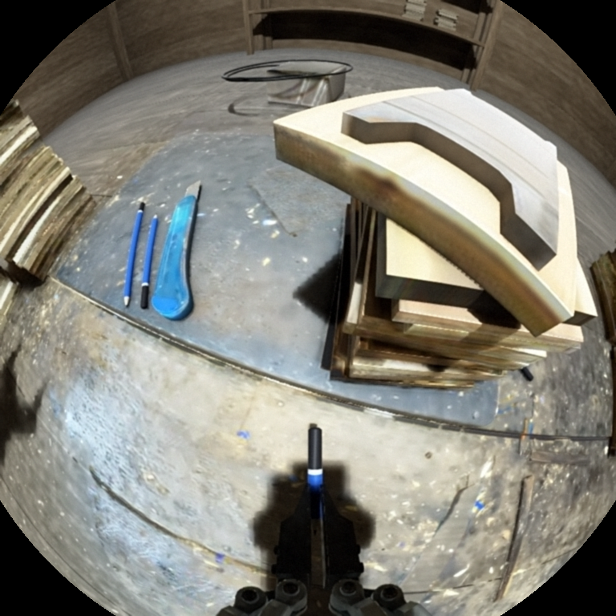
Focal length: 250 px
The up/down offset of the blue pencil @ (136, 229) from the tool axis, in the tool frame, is 0.174m up.
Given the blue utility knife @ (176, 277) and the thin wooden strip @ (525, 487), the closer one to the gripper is the blue utility knife.
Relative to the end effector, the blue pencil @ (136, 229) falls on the left.
